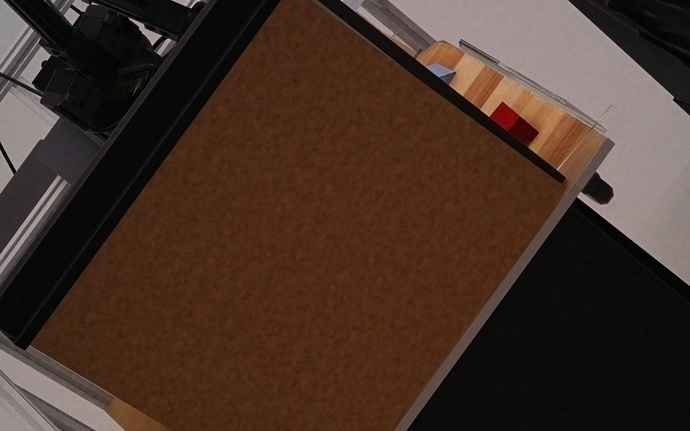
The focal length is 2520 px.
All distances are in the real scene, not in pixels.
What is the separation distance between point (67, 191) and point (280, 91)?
2.185 feet

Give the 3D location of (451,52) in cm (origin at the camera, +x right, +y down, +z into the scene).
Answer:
(9.5, -14.5, 224.1)

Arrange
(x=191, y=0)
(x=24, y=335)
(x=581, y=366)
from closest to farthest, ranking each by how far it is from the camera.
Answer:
(x=24, y=335) < (x=581, y=366) < (x=191, y=0)

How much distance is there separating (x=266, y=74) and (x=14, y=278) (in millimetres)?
239

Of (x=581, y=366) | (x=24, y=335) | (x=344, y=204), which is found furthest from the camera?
(x=581, y=366)

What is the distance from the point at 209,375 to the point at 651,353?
0.46 meters

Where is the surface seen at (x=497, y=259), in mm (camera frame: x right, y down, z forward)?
(125, 36, 2065)

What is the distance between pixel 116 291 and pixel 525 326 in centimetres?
40.3

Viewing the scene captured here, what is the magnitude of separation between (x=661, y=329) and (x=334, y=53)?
47.7 centimetres

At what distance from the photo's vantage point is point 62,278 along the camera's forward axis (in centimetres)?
183.4

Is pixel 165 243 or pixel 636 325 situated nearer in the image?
pixel 165 243

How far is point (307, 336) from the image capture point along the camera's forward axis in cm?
198.7

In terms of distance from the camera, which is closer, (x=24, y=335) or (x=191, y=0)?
(x=24, y=335)

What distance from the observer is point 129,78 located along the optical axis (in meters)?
2.29

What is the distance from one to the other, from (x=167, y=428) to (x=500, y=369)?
2.551ft

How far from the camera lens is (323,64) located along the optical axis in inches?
74.41

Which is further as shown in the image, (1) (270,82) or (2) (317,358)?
(2) (317,358)

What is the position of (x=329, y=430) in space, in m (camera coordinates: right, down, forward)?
(-0.012, 0.174, 2.039)

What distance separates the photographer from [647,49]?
256.5 centimetres

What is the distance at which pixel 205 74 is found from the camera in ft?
6.02

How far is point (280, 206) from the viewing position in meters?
1.92

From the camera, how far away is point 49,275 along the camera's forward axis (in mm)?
1829

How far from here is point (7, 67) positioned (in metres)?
2.65
